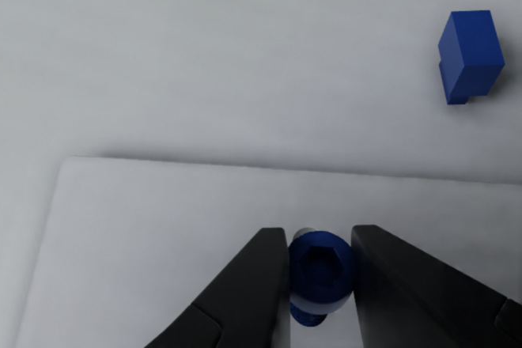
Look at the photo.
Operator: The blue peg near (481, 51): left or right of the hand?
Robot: right
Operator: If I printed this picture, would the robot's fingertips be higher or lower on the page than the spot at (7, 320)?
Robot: higher
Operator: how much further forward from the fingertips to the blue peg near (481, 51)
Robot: 86 mm
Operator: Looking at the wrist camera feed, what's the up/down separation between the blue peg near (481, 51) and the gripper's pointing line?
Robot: 21 mm up
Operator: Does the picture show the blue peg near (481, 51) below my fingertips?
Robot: no
